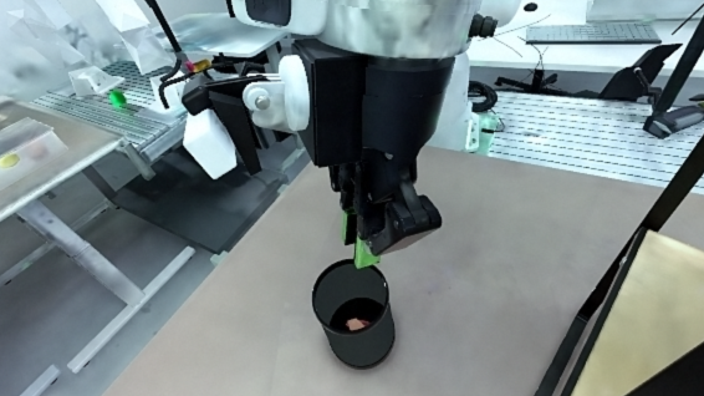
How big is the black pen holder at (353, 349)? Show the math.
Real span: about 12.1 cm
Opposite edges: (334, 262), (381, 363)
Span in the image = sqrt((381 - 334)^2 + (363 - 262)^2) = 111 px
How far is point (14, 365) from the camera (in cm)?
134.9
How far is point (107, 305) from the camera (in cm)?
149.6
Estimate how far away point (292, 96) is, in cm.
15.5
